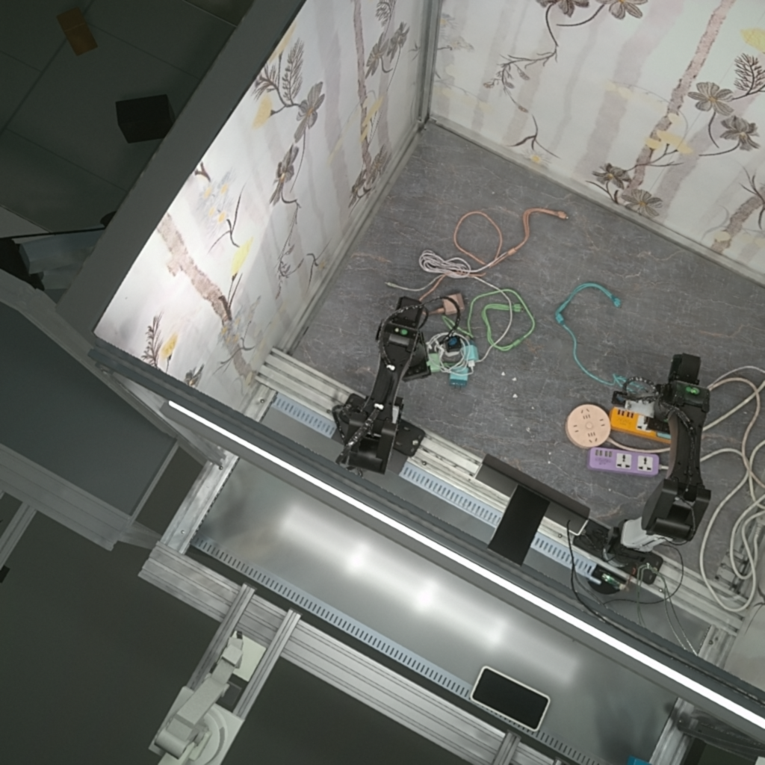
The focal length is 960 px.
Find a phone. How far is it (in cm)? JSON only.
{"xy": [530, 704], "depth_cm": 211.3}
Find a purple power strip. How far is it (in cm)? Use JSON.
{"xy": [624, 458], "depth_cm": 223.7}
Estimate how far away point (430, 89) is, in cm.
236.5
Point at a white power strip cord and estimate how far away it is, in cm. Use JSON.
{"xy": [716, 597], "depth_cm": 217.8}
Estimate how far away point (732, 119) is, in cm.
194.7
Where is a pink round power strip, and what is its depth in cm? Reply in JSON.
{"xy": [584, 423], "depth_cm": 224.8}
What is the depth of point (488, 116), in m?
2.38
